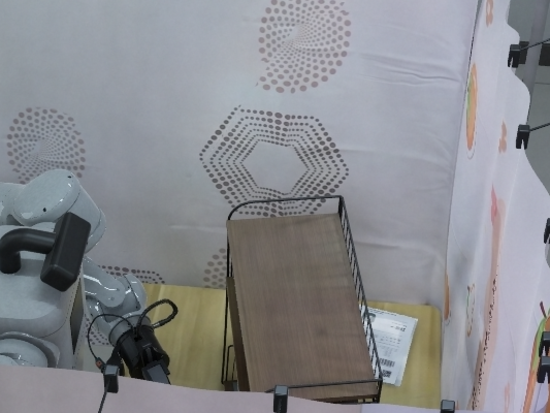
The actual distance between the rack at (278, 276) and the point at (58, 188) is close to 1.2 ft.
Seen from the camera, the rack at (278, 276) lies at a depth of 7.8 ft.
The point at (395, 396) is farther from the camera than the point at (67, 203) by 1.2 ft.
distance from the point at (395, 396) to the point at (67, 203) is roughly 2.5 ft
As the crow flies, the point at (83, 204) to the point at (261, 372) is 1.4 ft.
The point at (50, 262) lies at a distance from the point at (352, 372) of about 1.6 ft.
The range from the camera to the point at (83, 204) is 8.0 ft.
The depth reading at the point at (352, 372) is 7.4 ft.
